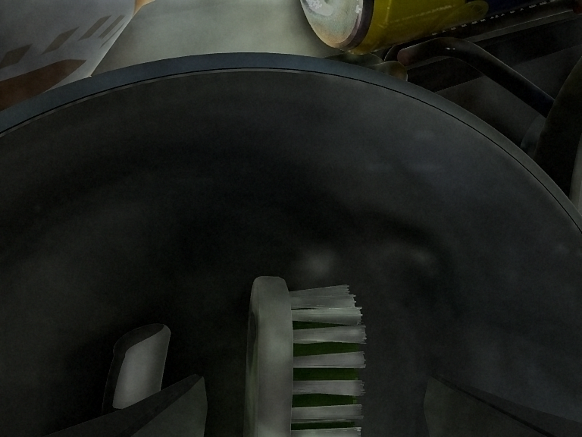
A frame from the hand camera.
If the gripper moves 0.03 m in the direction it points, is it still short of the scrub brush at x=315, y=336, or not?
No.
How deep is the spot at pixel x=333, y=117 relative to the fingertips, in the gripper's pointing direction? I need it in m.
0.021 m.
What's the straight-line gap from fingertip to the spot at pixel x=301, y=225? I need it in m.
0.059 m.
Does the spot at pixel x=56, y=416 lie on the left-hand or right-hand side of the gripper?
Left.
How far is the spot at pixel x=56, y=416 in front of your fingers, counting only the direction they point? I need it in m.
0.009 m.
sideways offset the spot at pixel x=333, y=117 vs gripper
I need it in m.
Right 0.003 m.
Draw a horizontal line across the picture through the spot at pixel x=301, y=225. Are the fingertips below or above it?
Below.
